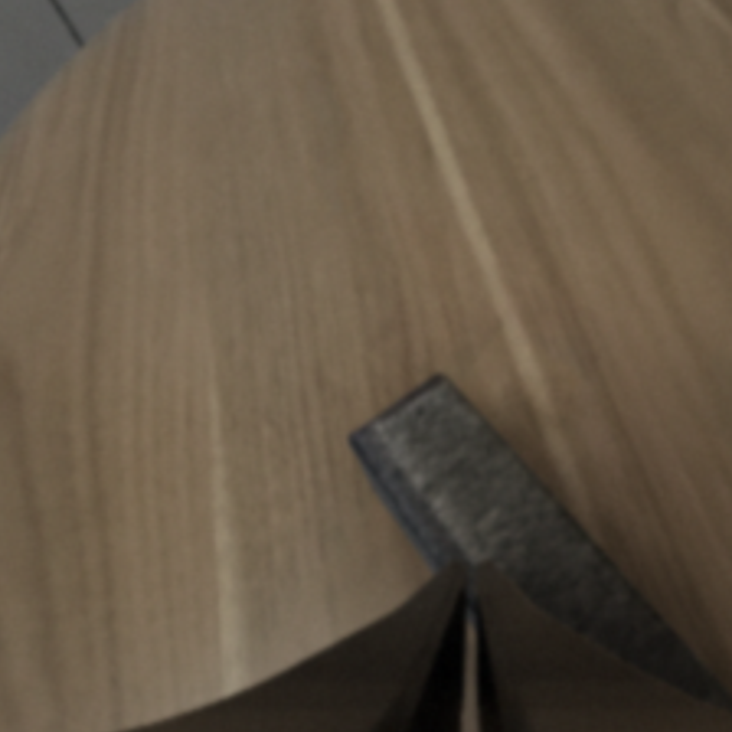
Q1. Give an estimate of the distance between the spot at (419, 488) and the spot at (377, 625). (in centimeters) A rough figure will do. Write numbers in words.
A1. Eight centimetres

Q2. Is the spot at (419, 488) or is the spot at (70, 354) the farther one from the camera?
A2. The spot at (70, 354)

Q3. Checking: how far is the spot at (714, 393) from the spot at (357, 236)? (in centimeters) A rough figure will do. Write numbers in words.
A3. Fifteen centimetres

Q4. Compared with the spot at (210, 181), is the spot at (714, 393) closer to the camera? Reply YES or NO.
A4. YES

Q5. The spot at (377, 625) or the spot at (357, 236): which one is nearer the camera?
A5. The spot at (377, 625)

Q6. How far do you reckon the spot at (210, 181) is from the spot at (70, 354)? (in centimeters) A rough figure will do. Write numbers in words.
A6. Nine centimetres

Q7. What depth does the camera see the spot at (730, 684) at? (in centimeters) A rough figure will do. Write numbers in words.
A7. Fifteen centimetres

